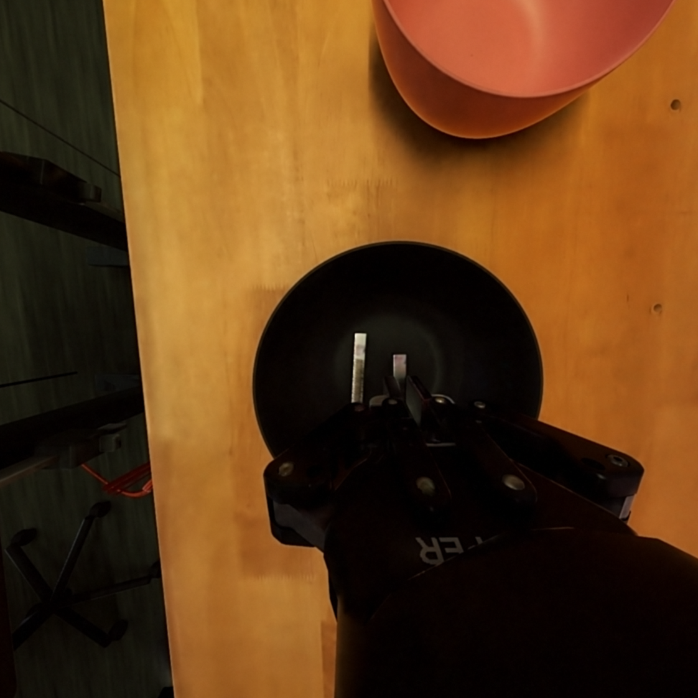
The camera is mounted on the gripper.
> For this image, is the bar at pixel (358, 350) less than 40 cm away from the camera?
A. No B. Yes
B
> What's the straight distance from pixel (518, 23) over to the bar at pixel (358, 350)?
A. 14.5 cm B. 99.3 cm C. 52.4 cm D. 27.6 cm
D
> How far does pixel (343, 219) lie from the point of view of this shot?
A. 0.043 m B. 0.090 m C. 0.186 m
C
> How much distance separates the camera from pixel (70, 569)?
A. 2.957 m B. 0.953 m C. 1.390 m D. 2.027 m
B
